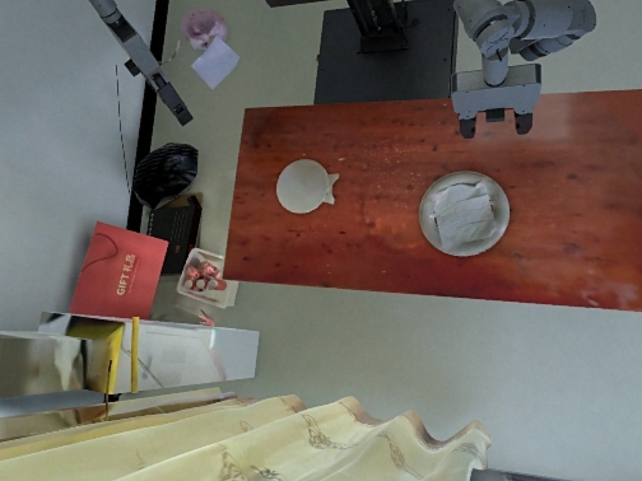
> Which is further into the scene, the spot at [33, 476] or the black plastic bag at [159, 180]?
The black plastic bag at [159, 180], it's more distant.
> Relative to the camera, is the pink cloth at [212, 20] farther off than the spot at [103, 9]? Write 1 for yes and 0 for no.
1
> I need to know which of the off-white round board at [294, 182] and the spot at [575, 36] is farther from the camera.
Probably the off-white round board at [294, 182].
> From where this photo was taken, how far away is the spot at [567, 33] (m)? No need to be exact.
Depth: 1.0 meters.
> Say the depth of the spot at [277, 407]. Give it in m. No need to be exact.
The camera is 1.9 meters from the spot at [277, 407].
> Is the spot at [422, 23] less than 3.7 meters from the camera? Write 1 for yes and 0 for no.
1
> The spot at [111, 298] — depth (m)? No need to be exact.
Its depth is about 2.2 meters.
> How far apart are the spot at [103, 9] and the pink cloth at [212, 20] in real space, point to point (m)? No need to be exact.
approx 1.7 meters
